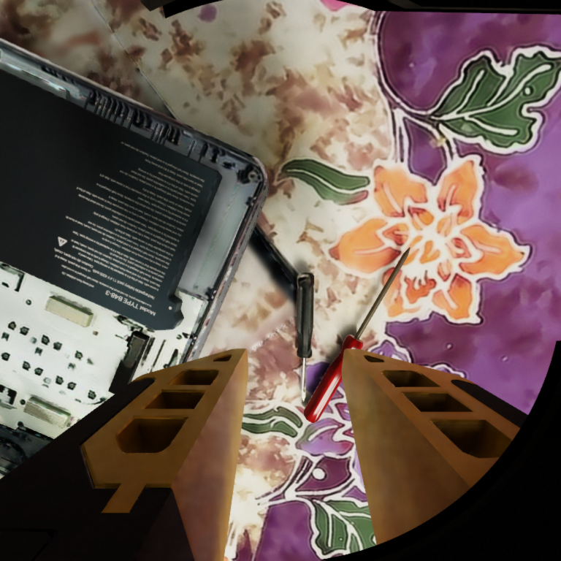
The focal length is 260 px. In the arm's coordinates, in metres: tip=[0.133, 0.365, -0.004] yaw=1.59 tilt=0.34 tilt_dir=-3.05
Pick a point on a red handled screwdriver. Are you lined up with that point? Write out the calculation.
Red handled screwdriver: pixel (329, 390)
Where the gripper would land: (291, 319)
Offset right in the picture ~ 0.023 m
Offset up in the picture ~ -0.039 m
Picture right, in the arm's axes = (cos(yaw), sin(yaw)) = (cos(1.59), sin(1.59)) = (-0.019, 1.000)
Picture up, in the arm's axes = (-sin(yaw), cos(yaw)) = (-1.000, -0.019)
Move = offset right * picture right + offset up * picture up = 0.023 * (-0.019, 1.000) + (-0.039) * (-1.000, -0.019) = (0.039, 0.024) m
Target = tip + move = (0.133, 0.365) + (0.039, 0.024) = (0.172, 0.389) m
Length of the move = sqrt(0.039**2 + 0.024**2) = 0.046 m
Lined up (within 0.02 m)? 0.046 >= 0.02, so no
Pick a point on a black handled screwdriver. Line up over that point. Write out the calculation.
Black handled screwdriver: pixel (304, 297)
Where the gripper would land: (291, 319)
Offset right in the picture ~ 0.007 m
Offset up in the picture ~ 0.015 m
Picture right, in the arm's axes = (cos(yaw), sin(yaw)) = (cos(1.59), sin(1.59)) = (-0.019, 1.000)
Picture up, in the arm's axes = (-sin(yaw), cos(yaw)) = (-1.000, -0.019)
Move = offset right * picture right + offset up * picture up = 0.007 * (-0.019, 1.000) + 0.015 * (-1.000, -0.019) = (-0.015, 0.007) m
Target = tip + move = (0.133, 0.365) + (-0.015, 0.007) = (0.118, 0.372) m
Length of the move = sqrt((-0.015)**2 + 0.007**2) = 0.017 m
Lined up to begin with (within 0.02 m)? 0.017 < 0.02, so yes
